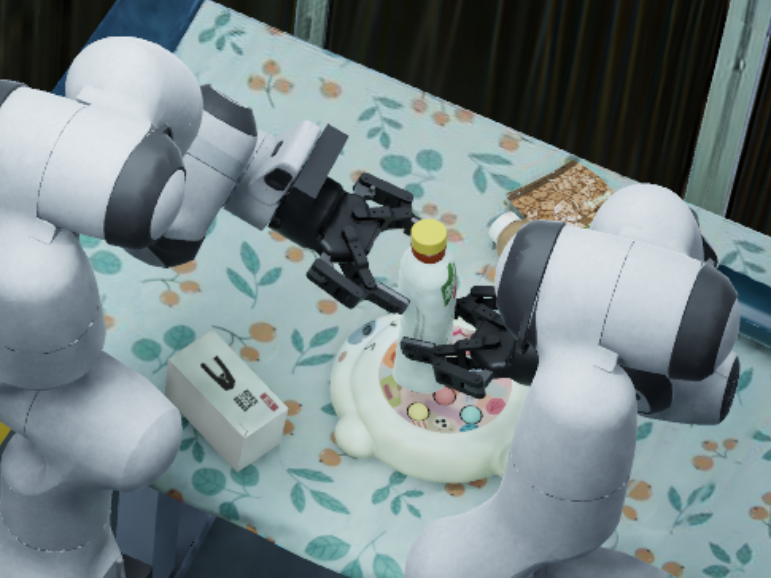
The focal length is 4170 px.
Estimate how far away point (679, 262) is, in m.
3.677
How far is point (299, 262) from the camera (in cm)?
452.5
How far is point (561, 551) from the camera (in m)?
3.738
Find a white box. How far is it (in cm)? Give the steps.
Pixel: (210, 367)
Edge pixels: (179, 352), (270, 449)
Size in pixels = sqrt((270 - 179)**2 + (449 - 352)**2) = 133 px
Physical size ~ 13.9 cm
Depth = focal length * physical size / size in pixels = 4170 * 13.9 / 133 = 435.8 cm
